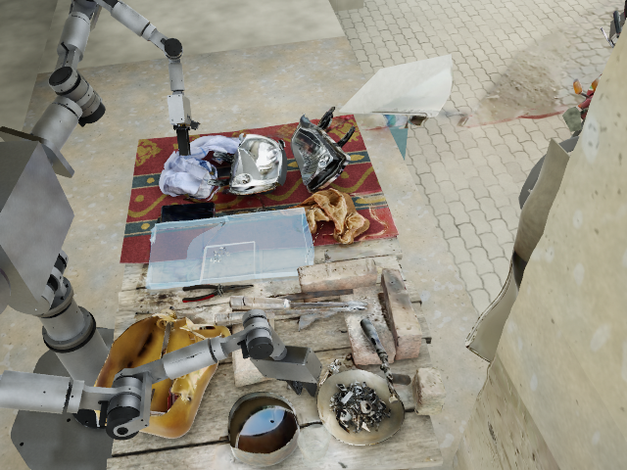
### Depth reading at the dark flat metal bar at pixel x=321, y=294 (centimetres)? Answer in JSON.
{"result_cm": 151}

### Depth reading at the headlight at pixel x=265, y=153 (centimetres)? Answer in JSON.
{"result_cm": 188}

### Depth reading at the small brick at pixel x=430, y=387 (centimetres)? Answer in JSON.
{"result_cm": 127}

### Depth reading at the round metal pot at pixel x=269, y=418 (centimetres)? Answer in JSON.
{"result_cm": 130}

### Depth reading at the brown rag at pixel x=349, y=224 (centimetres)? Answer in JSON.
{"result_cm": 172}

### Depth reading at point x=136, y=379 (centimetres)? Answer in JSON.
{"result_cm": 111}

### Compute the depth of point x=42, y=200 in camera coordinates. I need it in centimetres. Answer in JSON.
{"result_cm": 132}

